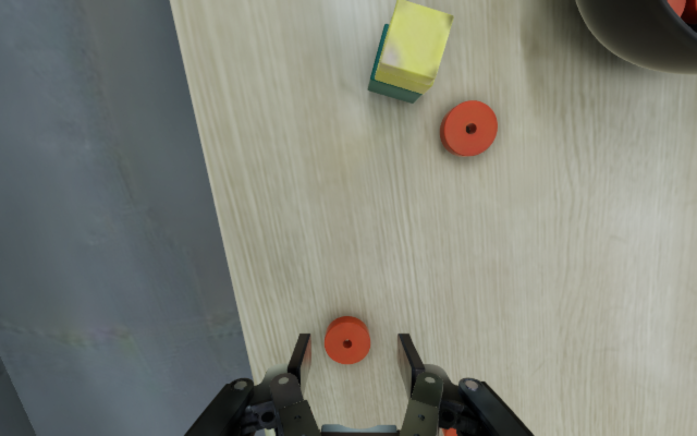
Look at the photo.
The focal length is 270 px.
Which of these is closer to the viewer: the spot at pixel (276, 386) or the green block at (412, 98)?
The spot at pixel (276, 386)
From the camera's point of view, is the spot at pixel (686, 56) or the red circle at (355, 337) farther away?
The red circle at (355, 337)
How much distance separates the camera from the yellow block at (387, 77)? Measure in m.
0.16 meters
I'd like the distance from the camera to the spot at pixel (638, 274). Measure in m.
0.21 meters
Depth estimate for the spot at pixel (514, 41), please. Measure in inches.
7 inches
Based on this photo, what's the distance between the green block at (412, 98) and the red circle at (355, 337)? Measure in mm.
177 millimeters
